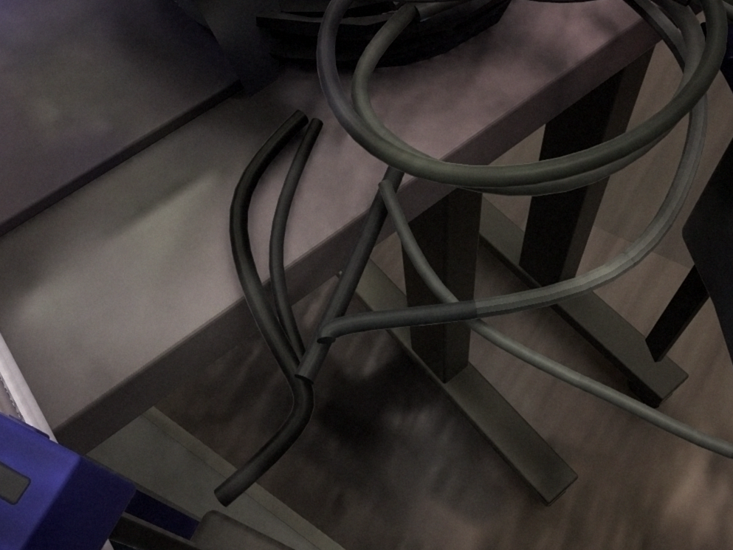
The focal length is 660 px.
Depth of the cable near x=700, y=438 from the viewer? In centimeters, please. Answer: Around 14.7 cm.
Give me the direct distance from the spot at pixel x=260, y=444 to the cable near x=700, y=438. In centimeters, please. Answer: Around 99.1 cm.
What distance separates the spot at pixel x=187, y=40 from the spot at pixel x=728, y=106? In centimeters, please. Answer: Around 137.7 cm.
